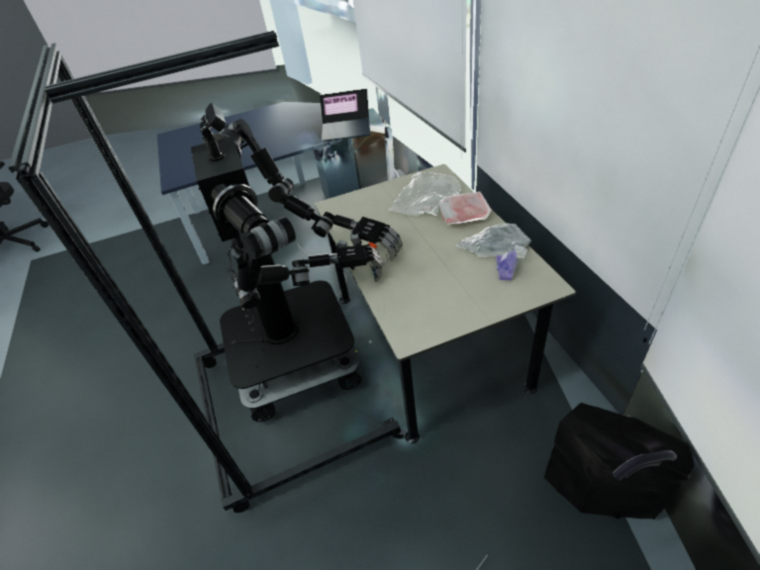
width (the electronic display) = 34 cm
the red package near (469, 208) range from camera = 239 cm
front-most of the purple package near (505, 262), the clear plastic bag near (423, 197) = the purple package
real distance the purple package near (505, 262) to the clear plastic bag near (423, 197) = 64 cm
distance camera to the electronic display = 347 cm
